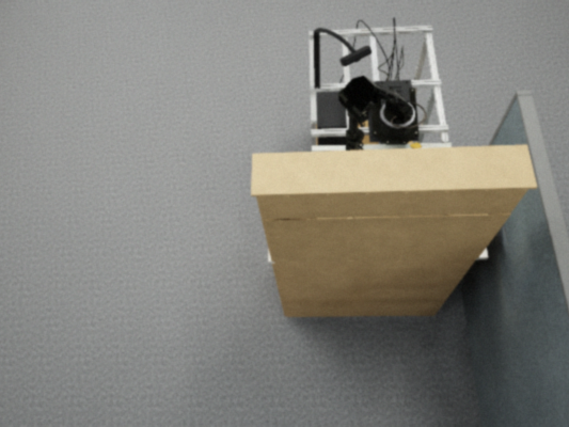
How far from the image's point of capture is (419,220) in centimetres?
131.7

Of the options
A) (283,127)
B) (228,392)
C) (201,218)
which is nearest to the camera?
(228,392)

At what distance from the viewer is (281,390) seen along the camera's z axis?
2.038m

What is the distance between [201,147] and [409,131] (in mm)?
1167

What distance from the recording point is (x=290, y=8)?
293.4 centimetres

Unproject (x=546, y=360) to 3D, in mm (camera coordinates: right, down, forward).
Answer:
(684, 384, 1374)

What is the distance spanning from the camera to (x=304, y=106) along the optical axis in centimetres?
263.0

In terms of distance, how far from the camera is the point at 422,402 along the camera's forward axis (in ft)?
6.515

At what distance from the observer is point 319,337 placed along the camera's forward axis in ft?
6.947

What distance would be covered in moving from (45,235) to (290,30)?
1650mm

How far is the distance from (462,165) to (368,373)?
1.120 m

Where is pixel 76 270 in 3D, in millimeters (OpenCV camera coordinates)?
(-925, 254, 2315)

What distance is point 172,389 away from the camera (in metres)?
2.065

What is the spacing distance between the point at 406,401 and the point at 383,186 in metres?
1.140

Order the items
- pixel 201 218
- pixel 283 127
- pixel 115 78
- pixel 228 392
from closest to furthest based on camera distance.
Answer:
pixel 228 392
pixel 201 218
pixel 283 127
pixel 115 78

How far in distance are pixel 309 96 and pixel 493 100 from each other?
0.905 meters

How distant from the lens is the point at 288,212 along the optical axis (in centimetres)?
128.8

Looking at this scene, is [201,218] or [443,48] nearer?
[201,218]

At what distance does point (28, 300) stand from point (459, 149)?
192.2cm

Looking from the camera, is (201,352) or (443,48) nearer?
(201,352)

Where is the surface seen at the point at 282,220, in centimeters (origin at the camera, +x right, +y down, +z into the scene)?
(-0.5, 1.8, 132.0)

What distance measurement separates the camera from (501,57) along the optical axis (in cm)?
268.6
